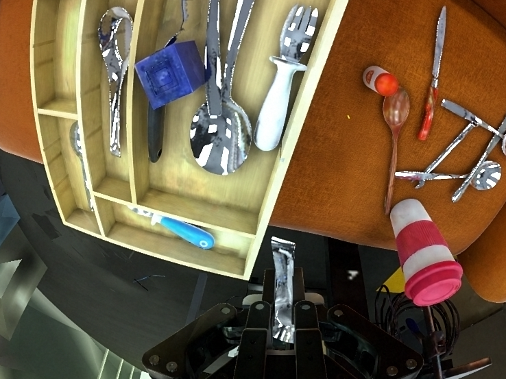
The gap from the gripper tips to the white handled fork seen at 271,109 is around 13.8 centimeters.
The gripper's remaining advance to be level with the silver wrench seen at 459,137 is 19.7 centimeters.
For the fingers to line up with the silver wrench seen at 459,137, the hand should shift 28.6 centimeters to the right.
Only counting the approach direction, the small white container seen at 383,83 is forward of the fingertip plane by 12.9 centimeters.
